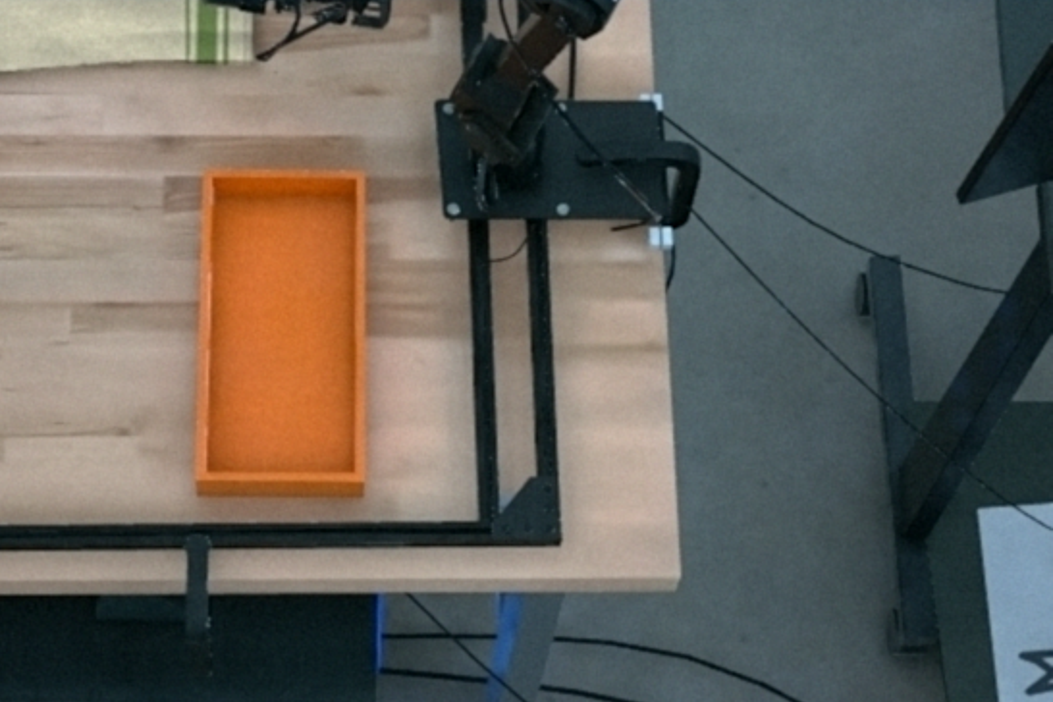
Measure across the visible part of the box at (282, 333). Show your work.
Physical size ~ 15.2 cm
Opposite edges: (199, 333), (364, 333)
Size in the image = 364 - 199 = 165 px
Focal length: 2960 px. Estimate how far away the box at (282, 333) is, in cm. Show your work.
Distance from the camera = focal length * physical size / size in the image = 2960 * 15.2 / 165 = 272.7 cm
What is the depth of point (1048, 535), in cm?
349.6
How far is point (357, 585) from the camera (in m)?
2.68
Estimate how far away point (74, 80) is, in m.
2.86
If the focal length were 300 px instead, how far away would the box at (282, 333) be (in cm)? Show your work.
Distance from the camera = focal length * physical size / size in the image = 300 * 15.2 / 165 = 27.6 cm
